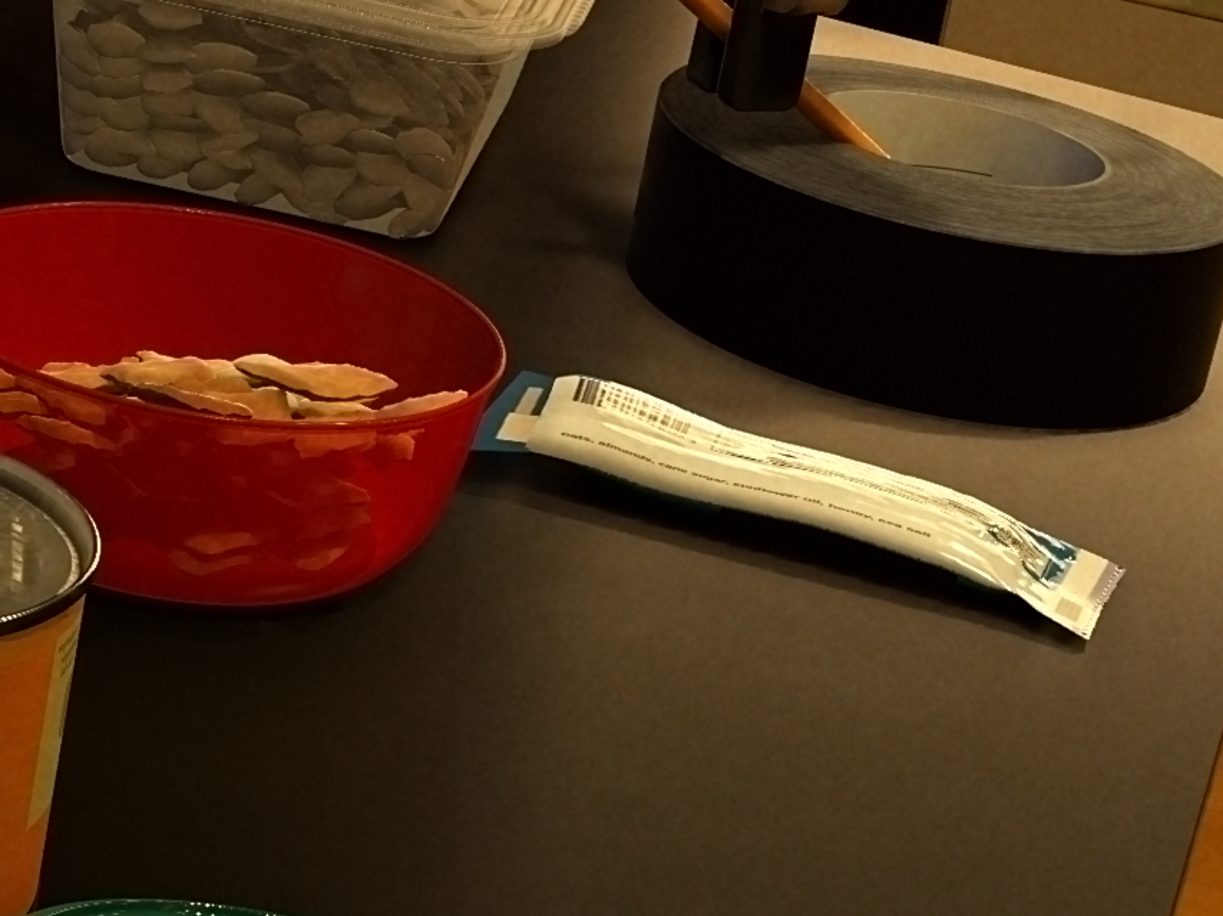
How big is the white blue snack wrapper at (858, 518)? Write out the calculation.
Physical size ≈ 14.2 cm
Edges: (493, 403), (1109, 597)
Apparent size = sqrt((1109 - 493)^2 + (597 - 403)^2) = 646 px
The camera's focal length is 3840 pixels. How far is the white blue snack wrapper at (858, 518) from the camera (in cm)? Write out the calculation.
Distance from the camera = focal length * physical size / apparent size = 3840 * 14.2 / 646 = 84.4 cm
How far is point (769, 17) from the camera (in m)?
0.923
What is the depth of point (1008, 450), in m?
0.921
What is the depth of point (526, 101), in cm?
112.5
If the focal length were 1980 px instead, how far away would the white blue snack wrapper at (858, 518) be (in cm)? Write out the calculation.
Distance from the camera = focal length * physical size / apparent size = 1980 * 14.2 / 646 = 43.5 cm
